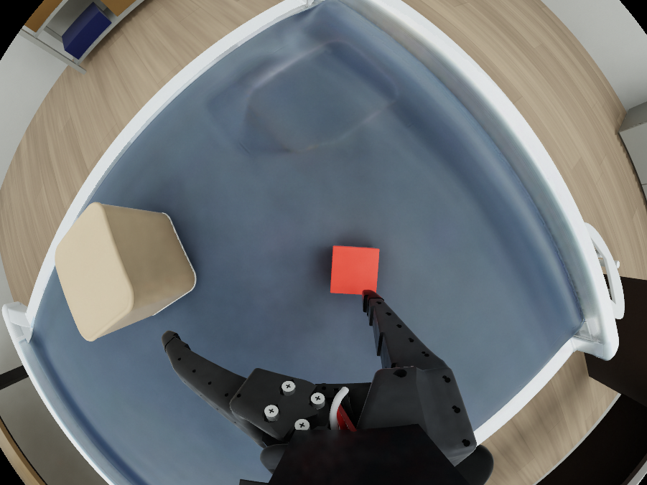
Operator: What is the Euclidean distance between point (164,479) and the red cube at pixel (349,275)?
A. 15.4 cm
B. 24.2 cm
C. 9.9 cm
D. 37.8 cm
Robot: D. 37.8 cm
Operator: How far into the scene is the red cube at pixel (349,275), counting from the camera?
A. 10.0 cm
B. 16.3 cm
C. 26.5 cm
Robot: B. 16.3 cm
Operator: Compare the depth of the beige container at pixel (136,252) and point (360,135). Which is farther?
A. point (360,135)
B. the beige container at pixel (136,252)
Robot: A. point (360,135)
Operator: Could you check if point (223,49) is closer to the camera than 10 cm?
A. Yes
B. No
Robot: B. No
